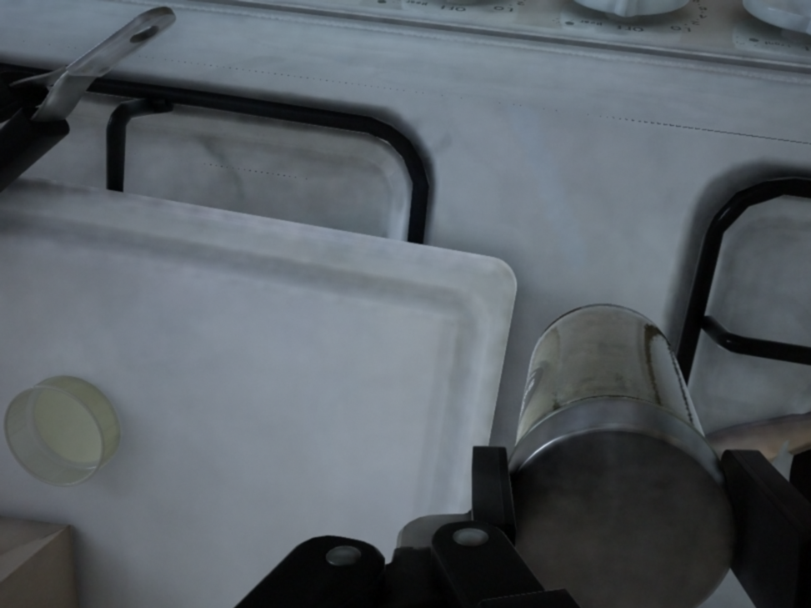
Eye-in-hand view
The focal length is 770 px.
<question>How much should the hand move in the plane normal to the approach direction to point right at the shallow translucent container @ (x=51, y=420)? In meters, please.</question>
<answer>left: 0.193 meters, down: 0.037 meters</answer>
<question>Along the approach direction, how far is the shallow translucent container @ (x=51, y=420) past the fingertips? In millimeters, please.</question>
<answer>133 millimeters</answer>
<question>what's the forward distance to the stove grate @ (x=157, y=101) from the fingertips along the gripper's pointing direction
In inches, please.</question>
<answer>6.3 inches</answer>
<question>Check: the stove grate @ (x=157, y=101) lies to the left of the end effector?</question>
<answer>yes</answer>
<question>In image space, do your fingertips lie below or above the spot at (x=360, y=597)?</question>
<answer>above</answer>
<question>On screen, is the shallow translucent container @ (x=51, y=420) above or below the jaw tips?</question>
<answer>above</answer>
